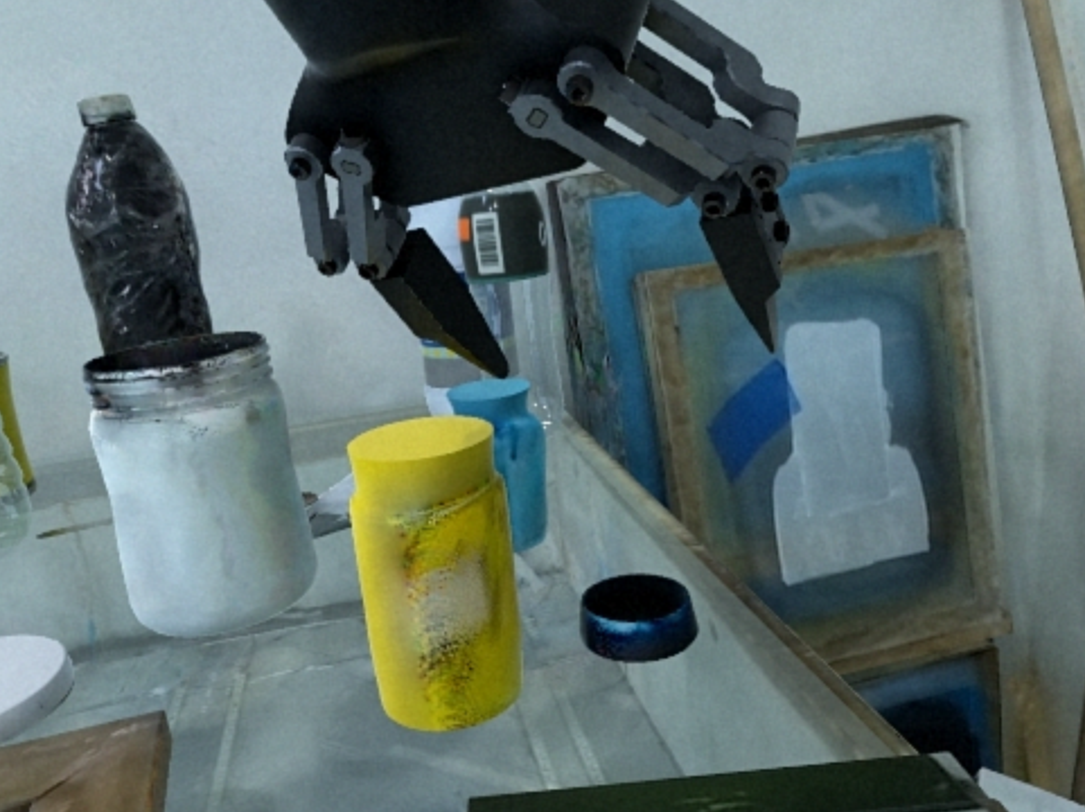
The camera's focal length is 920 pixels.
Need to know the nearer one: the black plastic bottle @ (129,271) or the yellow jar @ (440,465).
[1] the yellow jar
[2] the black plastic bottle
1
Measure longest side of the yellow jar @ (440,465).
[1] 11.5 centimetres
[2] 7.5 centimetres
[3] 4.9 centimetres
1
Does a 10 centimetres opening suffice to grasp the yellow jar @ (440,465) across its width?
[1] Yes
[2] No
1
